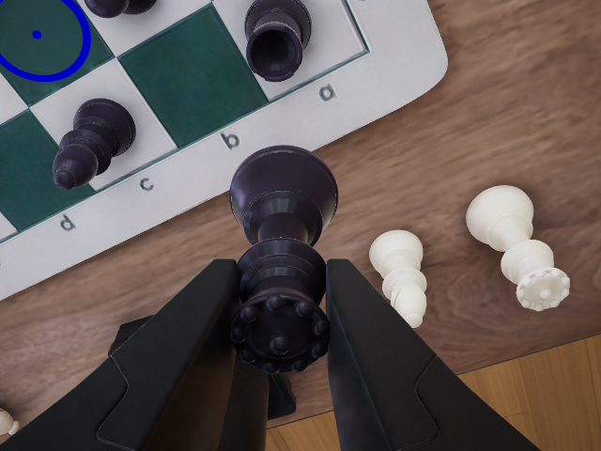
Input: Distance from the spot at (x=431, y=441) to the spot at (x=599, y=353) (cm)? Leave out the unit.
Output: 138.3
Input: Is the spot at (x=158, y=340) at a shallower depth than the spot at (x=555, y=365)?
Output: Yep.
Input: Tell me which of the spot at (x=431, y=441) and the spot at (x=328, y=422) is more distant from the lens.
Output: spot at (x=328, y=422)
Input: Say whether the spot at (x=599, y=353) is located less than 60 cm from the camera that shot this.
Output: Nope.
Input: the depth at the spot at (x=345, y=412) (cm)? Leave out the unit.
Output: 8.7
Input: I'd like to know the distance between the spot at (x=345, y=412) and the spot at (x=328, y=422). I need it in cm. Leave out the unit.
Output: 135.8
